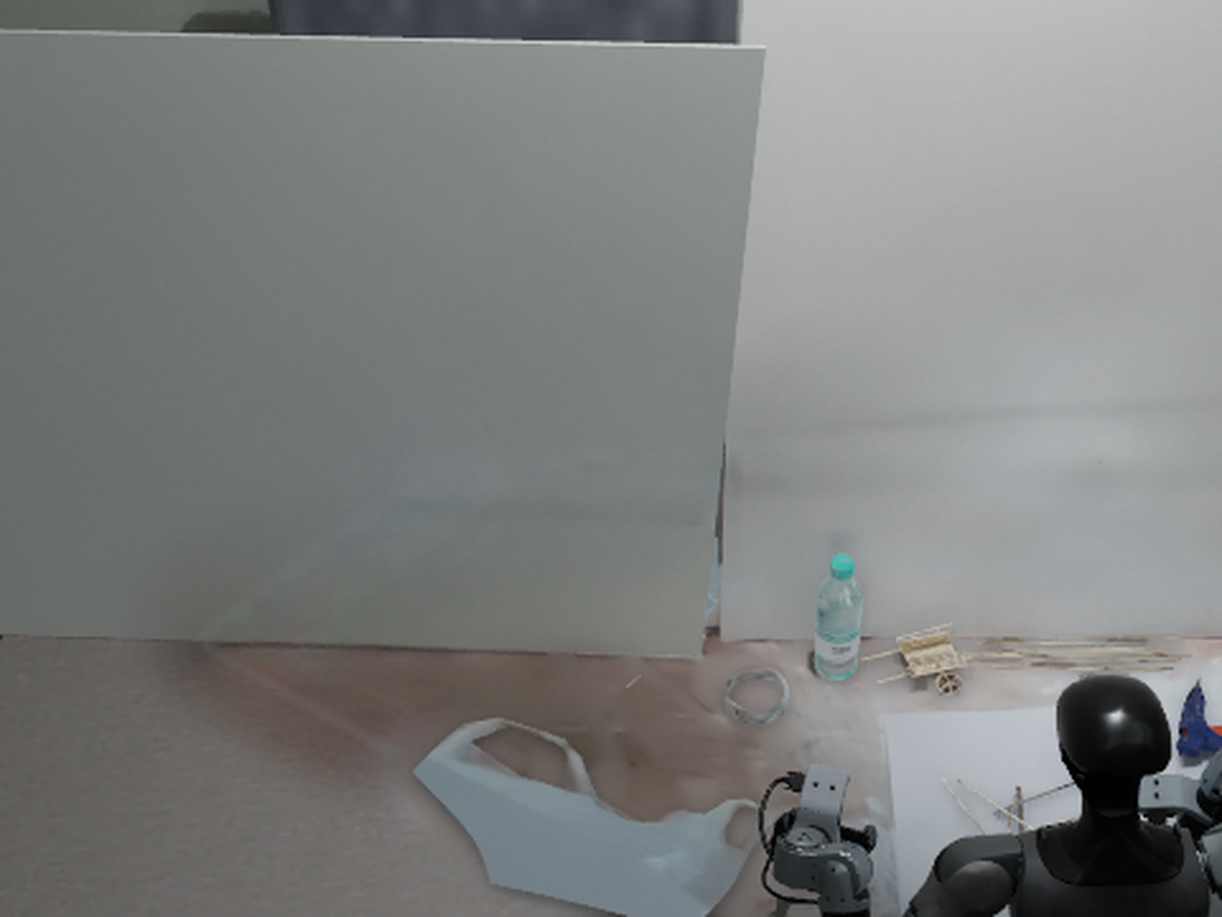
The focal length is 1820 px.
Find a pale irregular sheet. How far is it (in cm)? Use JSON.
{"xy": [530, 831], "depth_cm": 233.9}
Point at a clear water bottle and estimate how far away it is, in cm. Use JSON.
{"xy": [849, 607], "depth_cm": 245.9}
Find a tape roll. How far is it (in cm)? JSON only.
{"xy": [747, 719], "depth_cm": 249.5}
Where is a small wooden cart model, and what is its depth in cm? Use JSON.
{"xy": [915, 648], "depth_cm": 257.0}
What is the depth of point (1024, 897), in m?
1.93
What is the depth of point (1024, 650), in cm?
259.9
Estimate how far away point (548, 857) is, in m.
2.31
